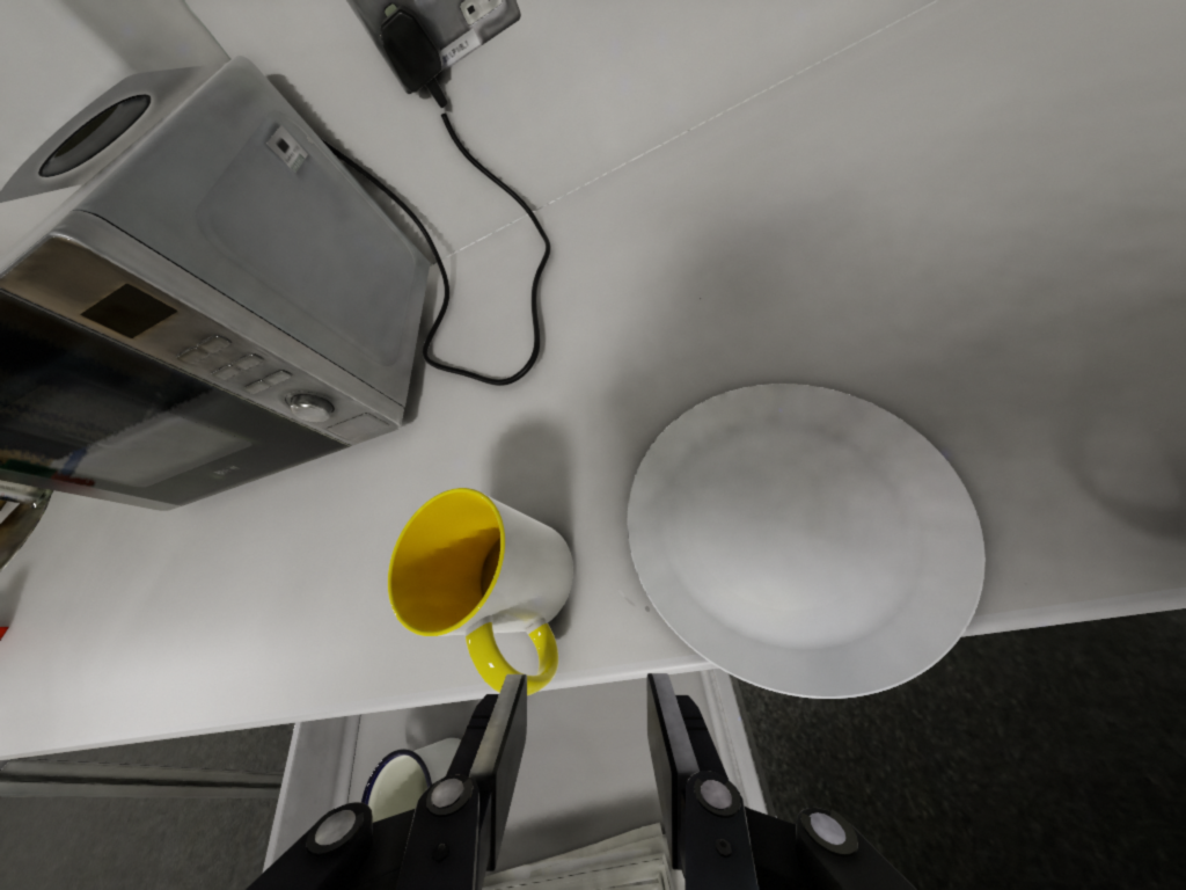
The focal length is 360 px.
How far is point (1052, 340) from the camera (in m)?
0.222
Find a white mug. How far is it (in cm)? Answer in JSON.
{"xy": [444, 582], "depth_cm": 24.9}
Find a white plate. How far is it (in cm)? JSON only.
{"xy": [769, 483], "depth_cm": 24.5}
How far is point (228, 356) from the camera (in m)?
0.284
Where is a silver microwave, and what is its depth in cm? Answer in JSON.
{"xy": [154, 392], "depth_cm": 30.9}
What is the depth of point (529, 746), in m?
0.407
